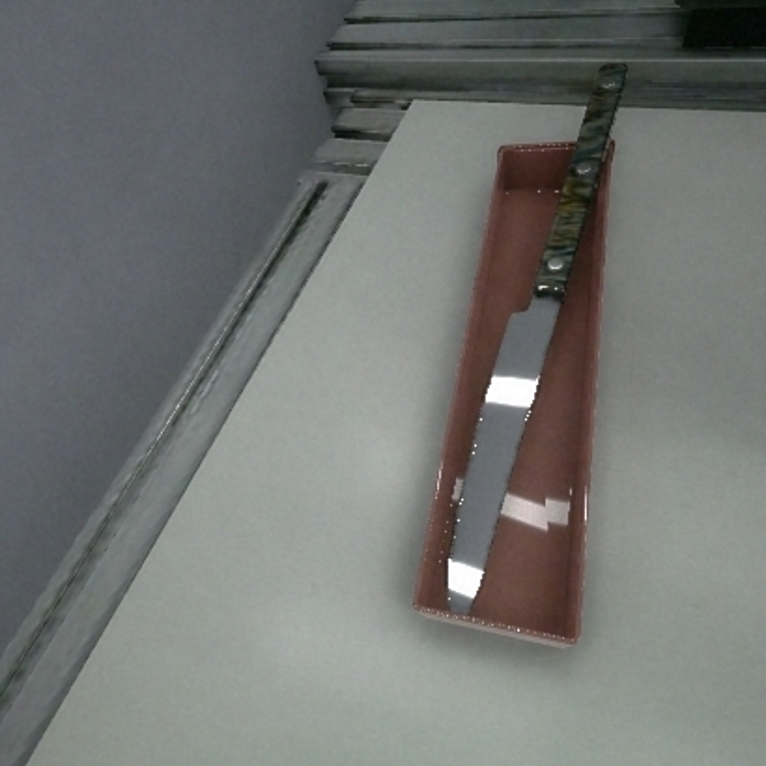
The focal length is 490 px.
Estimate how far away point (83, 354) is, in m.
0.24
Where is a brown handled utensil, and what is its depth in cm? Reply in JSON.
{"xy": [514, 357], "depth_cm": 18.1}
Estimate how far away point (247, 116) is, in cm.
29.1
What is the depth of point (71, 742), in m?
0.17
